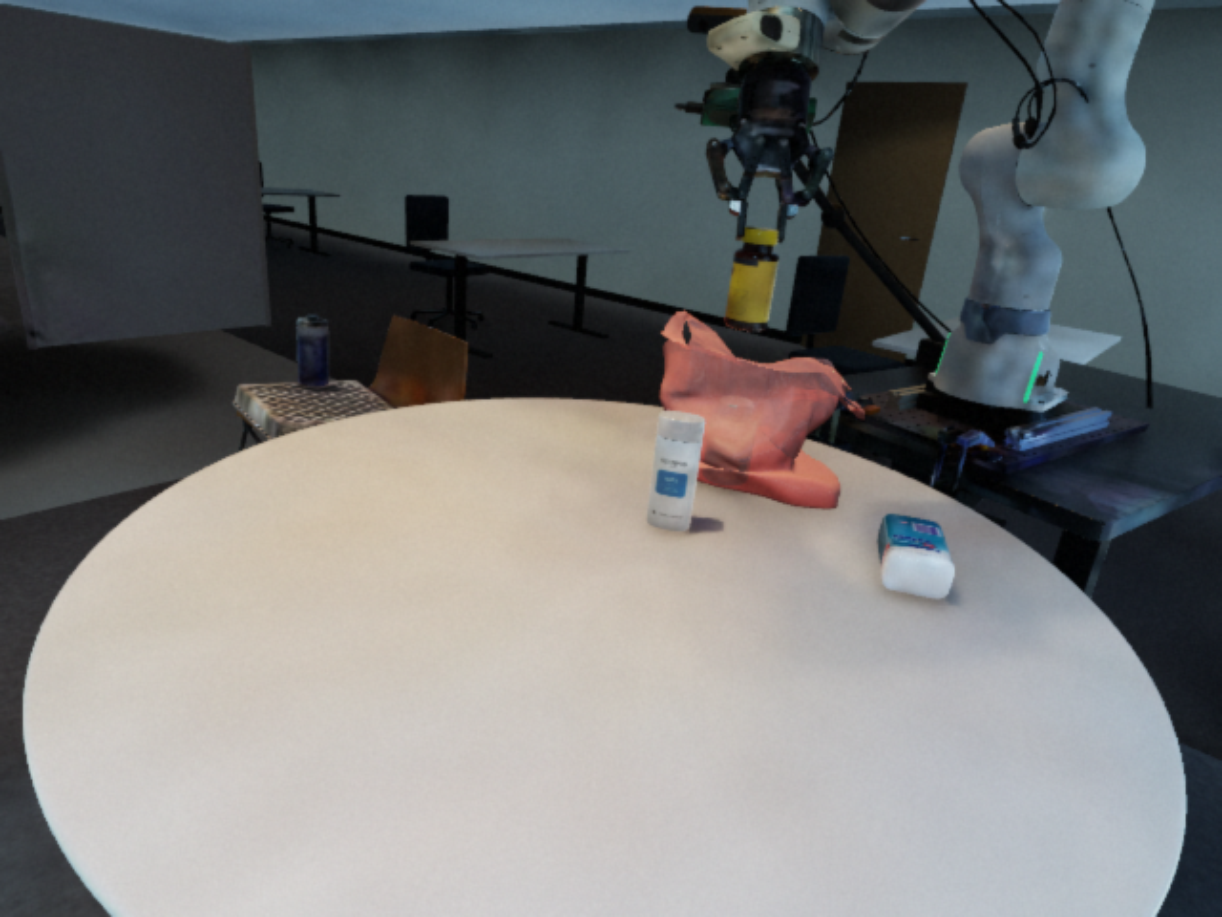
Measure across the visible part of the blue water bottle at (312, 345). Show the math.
Physical size: about 17.7 cm
Opposite edges: (312, 315), (312, 385)
Apparent size = 385 - 315 = 70 px
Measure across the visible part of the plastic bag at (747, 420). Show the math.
Physical size: about 14.8 cm
Opposite edges: (727, 488), (766, 363)
Apparent size = sqrt((766 - 727)^2 + (488 - 363)^2) = 131 px
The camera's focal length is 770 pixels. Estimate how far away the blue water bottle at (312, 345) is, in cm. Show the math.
Depth = focal length * physical size / apparent size = 770 * 17.7 / 70 = 194.7 cm
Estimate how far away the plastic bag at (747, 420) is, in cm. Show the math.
Depth = focal length * physical size / apparent size = 770 * 14.8 / 131 = 87.0 cm
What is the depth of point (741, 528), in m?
0.801
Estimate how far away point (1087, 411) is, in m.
1.224
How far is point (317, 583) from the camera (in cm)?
63.7
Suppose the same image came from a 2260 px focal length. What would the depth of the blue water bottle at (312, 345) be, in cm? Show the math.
Depth = focal length * physical size / apparent size = 2260 * 17.7 / 70 = 571.5 cm
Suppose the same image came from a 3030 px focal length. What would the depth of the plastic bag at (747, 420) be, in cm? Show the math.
Depth = focal length * physical size / apparent size = 3030 * 14.8 / 131 = 342.3 cm
